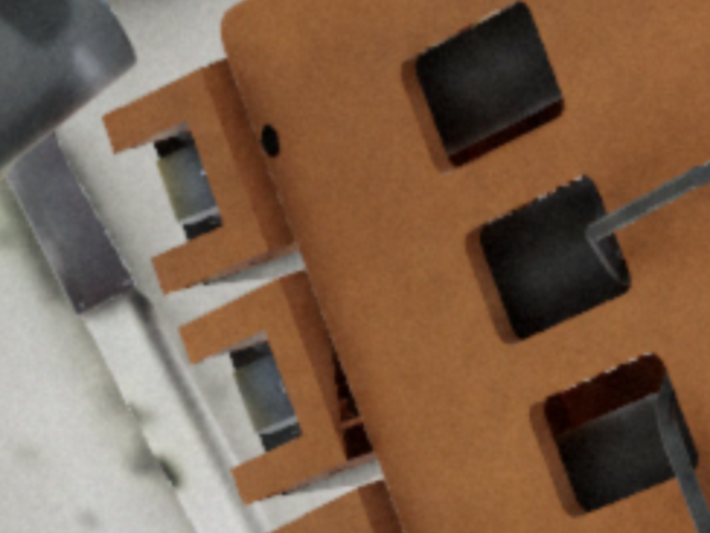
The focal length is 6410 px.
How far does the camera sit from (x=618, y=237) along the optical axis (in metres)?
0.951

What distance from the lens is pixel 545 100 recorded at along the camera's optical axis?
982 millimetres

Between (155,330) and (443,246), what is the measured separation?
36.2 cm

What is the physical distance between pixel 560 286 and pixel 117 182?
1.267 ft

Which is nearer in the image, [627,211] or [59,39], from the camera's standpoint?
[59,39]

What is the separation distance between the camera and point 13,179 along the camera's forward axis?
1340 mm

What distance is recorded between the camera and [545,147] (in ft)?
3.148

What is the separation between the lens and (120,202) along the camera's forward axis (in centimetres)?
135.3

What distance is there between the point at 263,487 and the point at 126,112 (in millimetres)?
65

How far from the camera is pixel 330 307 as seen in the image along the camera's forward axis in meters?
1.015

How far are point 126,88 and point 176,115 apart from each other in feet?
1.080

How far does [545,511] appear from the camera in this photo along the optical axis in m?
0.983

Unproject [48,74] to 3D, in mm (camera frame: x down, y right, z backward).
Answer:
(-25, -41, -846)

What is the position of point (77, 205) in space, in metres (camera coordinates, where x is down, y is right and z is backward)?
(-0.013, -0.058, -1.340)

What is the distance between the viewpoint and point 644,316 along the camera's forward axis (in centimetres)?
95.1

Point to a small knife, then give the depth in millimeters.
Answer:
[74,219], 1340 millimeters
